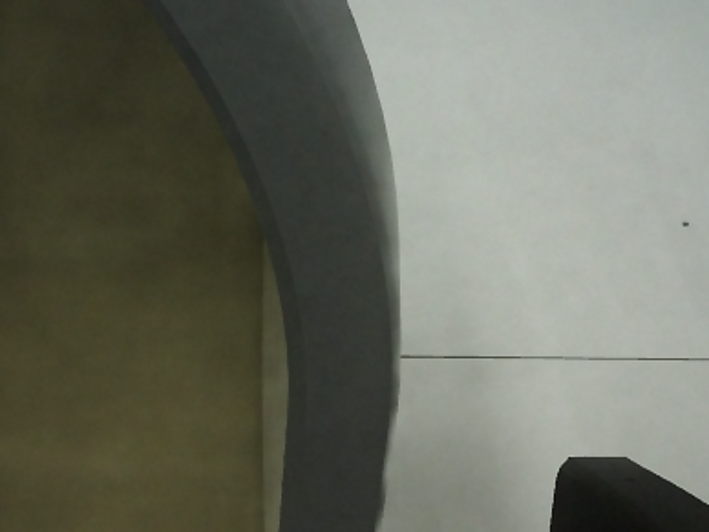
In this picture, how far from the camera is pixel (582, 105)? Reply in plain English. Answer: That's 27 inches.
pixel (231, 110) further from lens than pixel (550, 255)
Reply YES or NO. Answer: NO
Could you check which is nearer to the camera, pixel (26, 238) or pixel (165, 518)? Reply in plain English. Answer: Pixel (26, 238) is the nearer one.
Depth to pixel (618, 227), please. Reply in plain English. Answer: About 23 inches.
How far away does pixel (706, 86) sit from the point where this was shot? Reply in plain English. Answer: Depth: 28 inches.
